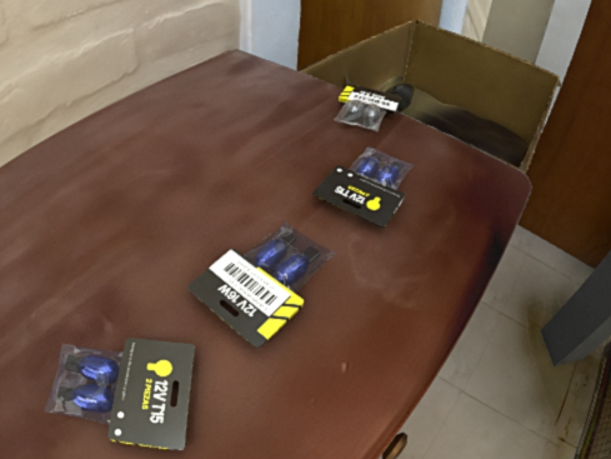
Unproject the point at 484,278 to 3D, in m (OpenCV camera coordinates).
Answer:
(0.120, 0.034, 0.247)

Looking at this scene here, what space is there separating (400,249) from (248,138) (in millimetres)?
168

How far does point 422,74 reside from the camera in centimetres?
92.4

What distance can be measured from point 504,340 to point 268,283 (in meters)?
1.162

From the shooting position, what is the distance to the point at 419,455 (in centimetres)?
89.7

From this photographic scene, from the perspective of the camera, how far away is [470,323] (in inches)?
46.28

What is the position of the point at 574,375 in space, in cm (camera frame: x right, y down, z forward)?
(86.7, 49.4, 102.5)

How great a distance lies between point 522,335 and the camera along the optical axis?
1138mm

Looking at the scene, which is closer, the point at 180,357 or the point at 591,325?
the point at 180,357

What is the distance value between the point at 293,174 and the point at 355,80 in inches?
20.83

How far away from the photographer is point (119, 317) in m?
0.215

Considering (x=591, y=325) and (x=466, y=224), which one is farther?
(x=591, y=325)

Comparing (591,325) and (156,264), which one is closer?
(156,264)

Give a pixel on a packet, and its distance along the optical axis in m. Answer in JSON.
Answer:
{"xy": [129, 384], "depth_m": 0.179}

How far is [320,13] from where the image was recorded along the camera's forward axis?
615 millimetres

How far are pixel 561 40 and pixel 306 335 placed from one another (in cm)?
126.0

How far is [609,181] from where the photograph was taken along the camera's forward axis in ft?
3.622

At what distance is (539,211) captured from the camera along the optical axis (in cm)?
137.5
